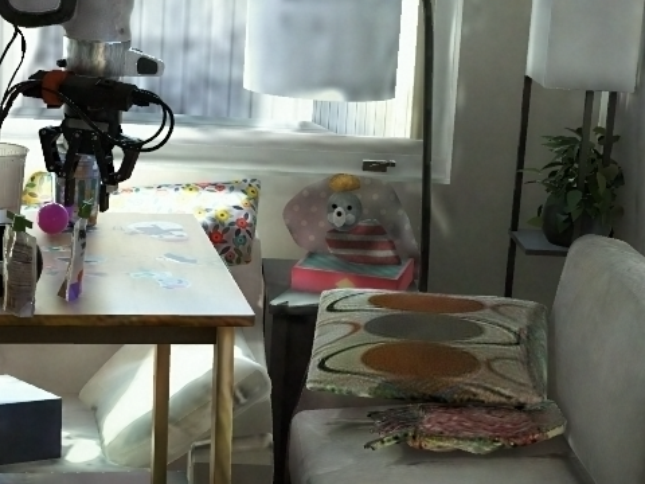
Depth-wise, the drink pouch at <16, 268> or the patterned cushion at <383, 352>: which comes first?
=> drink pouch
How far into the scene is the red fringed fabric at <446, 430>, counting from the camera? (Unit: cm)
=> 321
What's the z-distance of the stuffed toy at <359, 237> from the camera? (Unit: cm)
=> 384
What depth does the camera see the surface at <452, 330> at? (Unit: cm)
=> 340
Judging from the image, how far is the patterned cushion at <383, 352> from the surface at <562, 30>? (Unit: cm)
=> 91
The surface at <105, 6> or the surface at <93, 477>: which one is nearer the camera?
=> surface at <105, 6>
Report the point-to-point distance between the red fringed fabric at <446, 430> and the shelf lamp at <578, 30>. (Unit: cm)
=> 108
